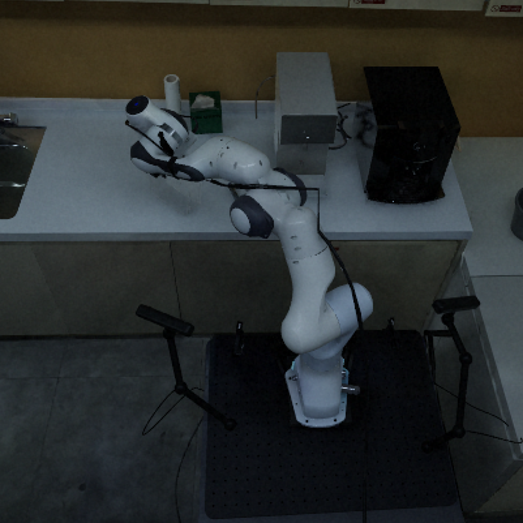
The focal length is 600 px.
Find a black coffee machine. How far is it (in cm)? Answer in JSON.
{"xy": [414, 123], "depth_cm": 193.4}
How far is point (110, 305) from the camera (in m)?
2.35
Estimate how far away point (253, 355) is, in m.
1.86
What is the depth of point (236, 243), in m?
2.11
